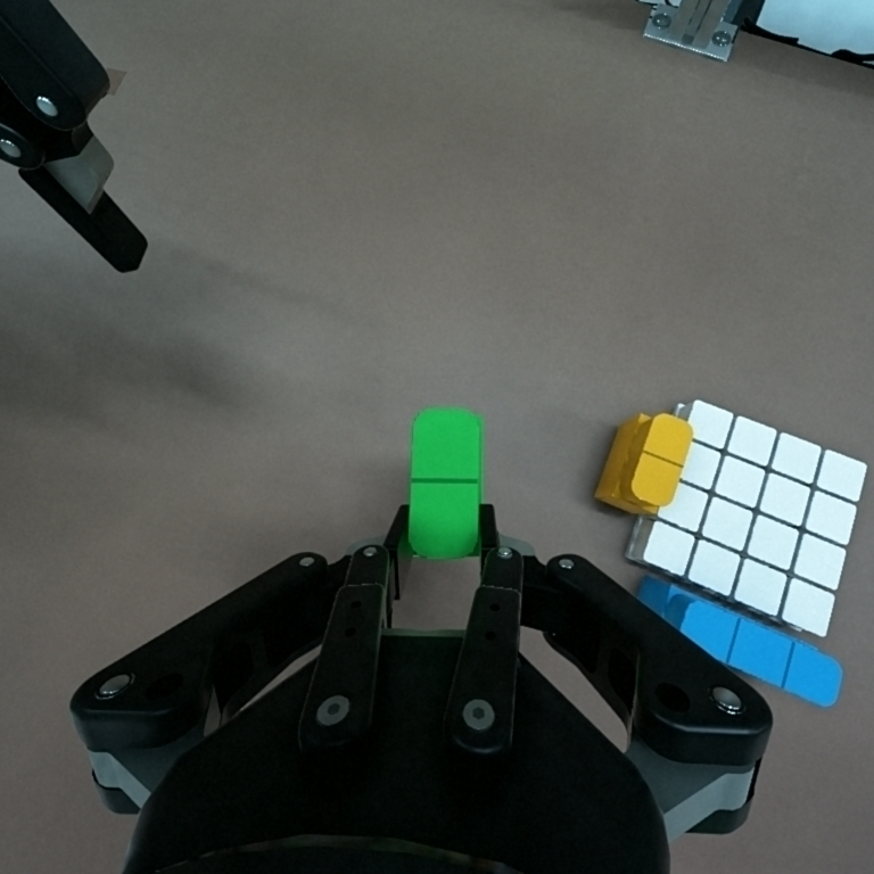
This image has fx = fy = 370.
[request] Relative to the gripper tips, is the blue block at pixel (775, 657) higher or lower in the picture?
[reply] Lower.
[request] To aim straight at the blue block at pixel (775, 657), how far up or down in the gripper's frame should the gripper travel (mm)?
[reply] 97 mm down.
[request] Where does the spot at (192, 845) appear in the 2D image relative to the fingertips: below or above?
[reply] Below.
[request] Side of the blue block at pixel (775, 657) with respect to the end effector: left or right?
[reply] Right.
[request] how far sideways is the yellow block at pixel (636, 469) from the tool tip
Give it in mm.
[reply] 115 mm right.
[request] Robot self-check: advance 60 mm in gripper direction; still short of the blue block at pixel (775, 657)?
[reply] No.
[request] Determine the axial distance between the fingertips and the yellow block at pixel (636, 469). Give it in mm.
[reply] 75 mm.
